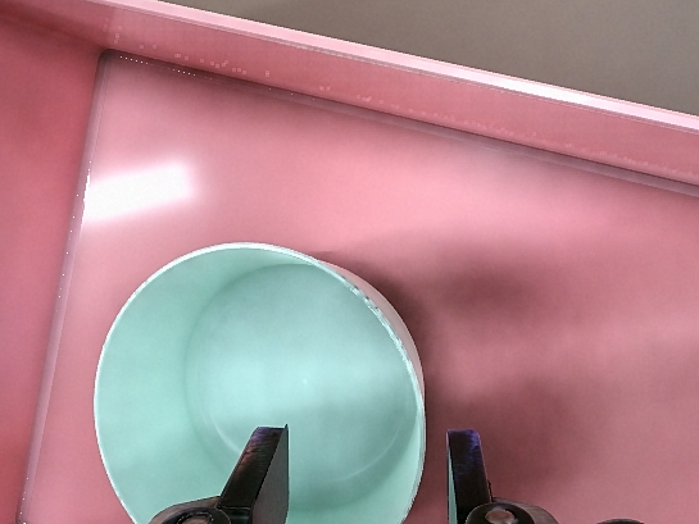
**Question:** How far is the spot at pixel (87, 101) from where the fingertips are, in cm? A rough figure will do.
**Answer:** 21 cm

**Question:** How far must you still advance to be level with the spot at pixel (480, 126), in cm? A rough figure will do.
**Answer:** 7 cm

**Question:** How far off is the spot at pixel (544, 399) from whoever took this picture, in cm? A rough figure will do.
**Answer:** 25 cm

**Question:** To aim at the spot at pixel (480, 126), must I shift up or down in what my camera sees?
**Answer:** up

